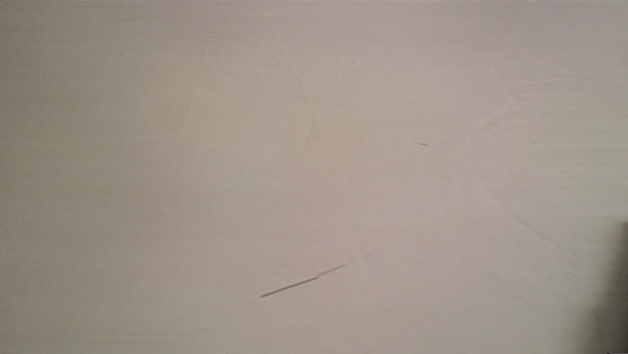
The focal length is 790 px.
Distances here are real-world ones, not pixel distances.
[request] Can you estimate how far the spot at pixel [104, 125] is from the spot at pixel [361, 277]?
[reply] Approx. 21.3 cm
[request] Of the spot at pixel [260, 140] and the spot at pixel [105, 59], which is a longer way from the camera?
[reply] The spot at pixel [105, 59]
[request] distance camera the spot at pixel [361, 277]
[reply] Approx. 38.8 cm
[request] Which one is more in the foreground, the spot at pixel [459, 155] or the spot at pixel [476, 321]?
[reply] The spot at pixel [476, 321]
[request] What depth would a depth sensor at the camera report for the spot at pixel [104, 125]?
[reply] Approx. 50.6 cm
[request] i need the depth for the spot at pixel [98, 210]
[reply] Approx. 43.3 cm
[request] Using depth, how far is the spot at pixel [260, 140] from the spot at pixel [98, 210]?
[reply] Approx. 11.0 cm
